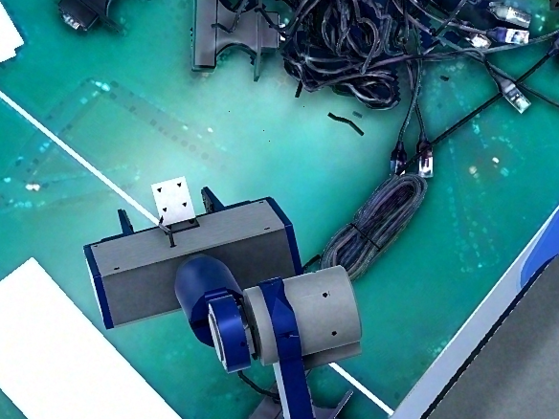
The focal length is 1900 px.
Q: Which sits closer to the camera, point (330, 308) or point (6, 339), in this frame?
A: Of point (330, 308) and point (6, 339), the camera is closer to point (330, 308).
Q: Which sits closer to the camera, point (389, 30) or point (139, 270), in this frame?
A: Of point (389, 30) and point (139, 270), the camera is closer to point (139, 270).
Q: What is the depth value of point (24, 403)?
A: The range from the camera to point (24, 403) is 1.60 m.
